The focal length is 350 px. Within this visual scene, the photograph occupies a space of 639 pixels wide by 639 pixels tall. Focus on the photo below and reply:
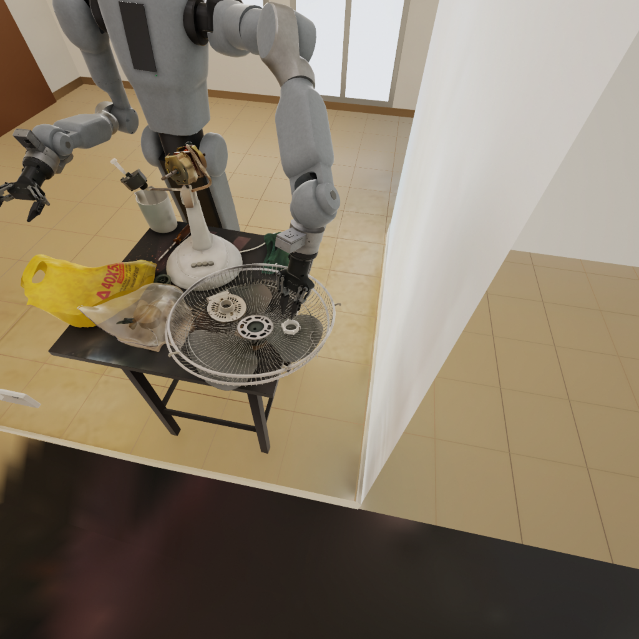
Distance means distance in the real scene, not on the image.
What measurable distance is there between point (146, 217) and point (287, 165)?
2.192 feet

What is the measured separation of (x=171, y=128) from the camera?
1.129m

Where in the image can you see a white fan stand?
(216, 253)

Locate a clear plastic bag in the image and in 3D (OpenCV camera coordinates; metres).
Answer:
(143, 309), at (-0.461, -0.027, 0.916)

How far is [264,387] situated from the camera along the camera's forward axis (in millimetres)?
866

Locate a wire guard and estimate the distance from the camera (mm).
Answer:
(213, 380), 752 mm

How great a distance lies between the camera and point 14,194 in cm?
94.7

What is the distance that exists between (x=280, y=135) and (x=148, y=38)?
57.1cm

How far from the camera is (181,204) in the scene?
1.423 m

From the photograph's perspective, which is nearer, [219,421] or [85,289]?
[85,289]

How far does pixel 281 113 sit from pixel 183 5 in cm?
51.6

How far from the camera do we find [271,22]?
68.1 centimetres

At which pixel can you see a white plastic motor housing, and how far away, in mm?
(165,216), 1161 mm

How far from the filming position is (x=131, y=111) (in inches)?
50.69

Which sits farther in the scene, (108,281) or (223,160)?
(223,160)

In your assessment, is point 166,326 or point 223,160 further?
point 223,160

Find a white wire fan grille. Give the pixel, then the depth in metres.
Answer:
(332, 319), 0.864 metres

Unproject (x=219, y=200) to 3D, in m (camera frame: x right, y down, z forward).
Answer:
(-0.395, -0.471, 1.389)

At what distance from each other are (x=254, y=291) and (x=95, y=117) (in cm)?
82.2

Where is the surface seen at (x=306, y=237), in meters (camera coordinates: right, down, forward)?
(-0.027, -0.172, 0.734)

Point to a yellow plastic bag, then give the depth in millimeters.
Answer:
(62, 302), 871 millimeters

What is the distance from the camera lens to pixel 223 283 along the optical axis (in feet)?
3.490

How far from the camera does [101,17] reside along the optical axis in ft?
3.146
